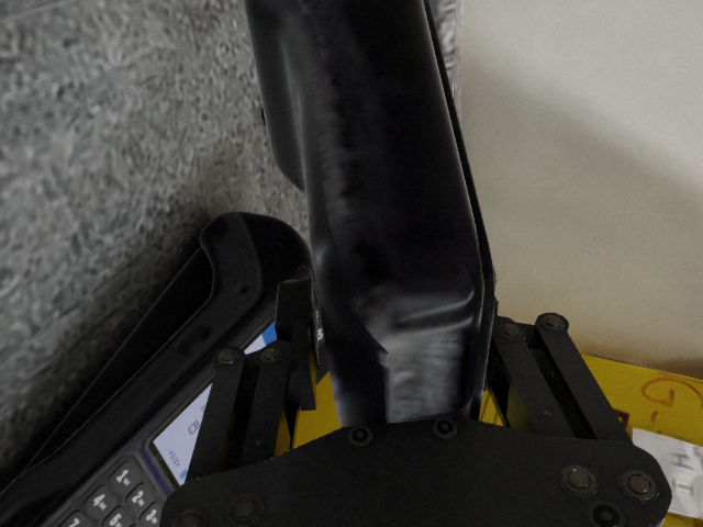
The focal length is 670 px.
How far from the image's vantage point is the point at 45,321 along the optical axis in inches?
9.08

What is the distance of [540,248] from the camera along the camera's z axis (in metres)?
0.445

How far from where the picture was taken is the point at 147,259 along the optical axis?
0.275 metres

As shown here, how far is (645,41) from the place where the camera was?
1.124ft

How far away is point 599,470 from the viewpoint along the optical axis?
0.396 feet

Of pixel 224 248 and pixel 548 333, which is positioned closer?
pixel 548 333

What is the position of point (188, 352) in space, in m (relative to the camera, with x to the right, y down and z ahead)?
(-0.060, 0.033, 0.249)

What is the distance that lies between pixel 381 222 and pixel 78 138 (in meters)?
0.149

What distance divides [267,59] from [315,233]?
0.098 metres

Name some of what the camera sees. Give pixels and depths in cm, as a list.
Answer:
- black rounded block (389, 224): 12.2 cm

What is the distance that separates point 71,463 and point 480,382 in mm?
152

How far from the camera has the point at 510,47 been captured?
371 mm

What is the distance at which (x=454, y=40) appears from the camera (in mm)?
363

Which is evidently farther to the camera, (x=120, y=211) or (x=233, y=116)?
(x=233, y=116)

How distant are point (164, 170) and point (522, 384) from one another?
185 millimetres

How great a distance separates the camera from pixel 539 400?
5.40 inches

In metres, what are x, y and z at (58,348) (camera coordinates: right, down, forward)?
(-0.104, 0.030, 0.239)

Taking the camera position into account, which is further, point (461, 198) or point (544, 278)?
point (544, 278)
